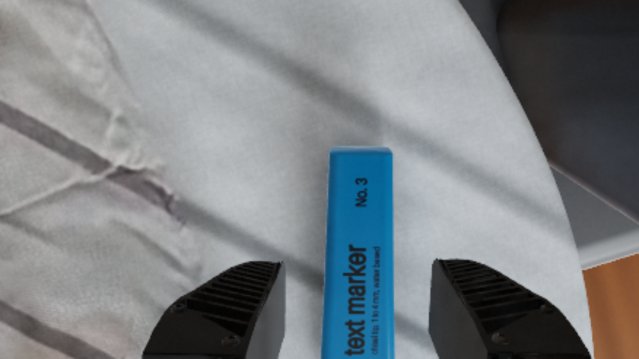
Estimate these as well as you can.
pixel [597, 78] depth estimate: 40 centimeters.
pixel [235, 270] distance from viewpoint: 18 centimeters.
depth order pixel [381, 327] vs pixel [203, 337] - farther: Pixel [381, 327].
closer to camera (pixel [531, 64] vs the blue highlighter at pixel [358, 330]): The blue highlighter at pixel [358, 330].
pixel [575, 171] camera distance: 51 centimeters.
